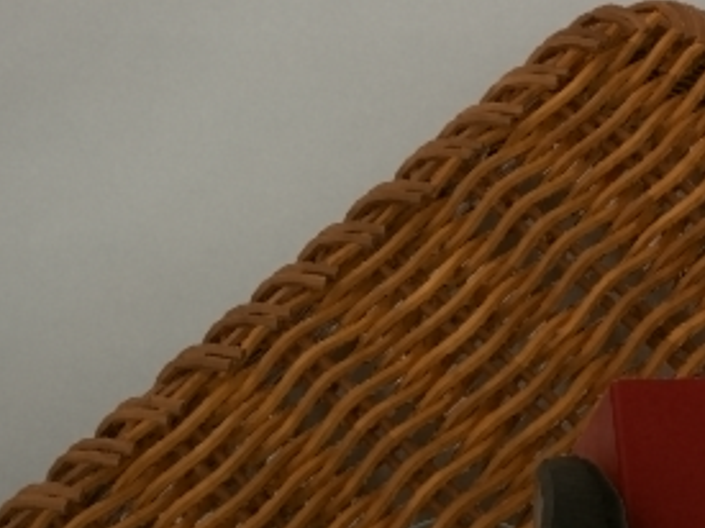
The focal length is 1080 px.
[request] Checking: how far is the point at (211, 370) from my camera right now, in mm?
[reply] 196
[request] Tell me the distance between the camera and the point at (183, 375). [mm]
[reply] 200
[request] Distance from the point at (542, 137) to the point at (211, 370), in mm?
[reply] 79
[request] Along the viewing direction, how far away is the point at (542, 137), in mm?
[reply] 212
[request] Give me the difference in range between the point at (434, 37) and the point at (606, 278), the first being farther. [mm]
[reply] 110
